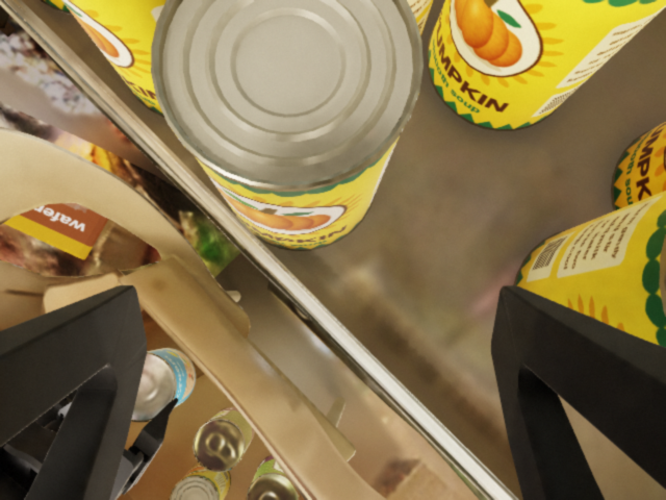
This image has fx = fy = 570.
- Relative to where the hand is now, is point (x=406, y=67) left or right?
Options: right | left
- right
- depth of point (x=322, y=144)
Options: 0.07 m | 0.11 m | 0.04 m
- 0.11 m
- how far in front of the tool tip is point (x=406, y=67), along the approach
Options: 0.04 m | 0.02 m
- 0.04 m
- Do I correct left or right to get aligned with point (x=232, y=81)?
Options: left | right
- left
- Point the gripper at point (x=322, y=144): going by the camera picture, up or down?
Options: down | up
- up
- How much farther forward along the tool axis is point (x=232, y=81) than the fingertips?
Options: 0.03 m | 0.02 m | 0.05 m | 0.07 m
- 0.03 m
